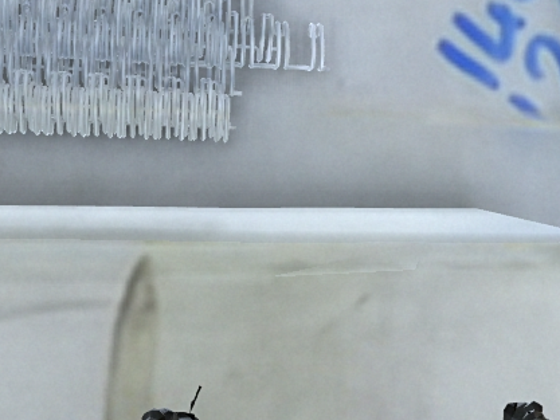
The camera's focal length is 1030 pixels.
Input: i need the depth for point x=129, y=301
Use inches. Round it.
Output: 6
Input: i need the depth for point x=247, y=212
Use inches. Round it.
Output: 10
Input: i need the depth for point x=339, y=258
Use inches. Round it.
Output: 7
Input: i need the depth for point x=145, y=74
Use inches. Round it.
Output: 10
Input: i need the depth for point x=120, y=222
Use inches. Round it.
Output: 8
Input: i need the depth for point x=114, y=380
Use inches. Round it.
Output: 6
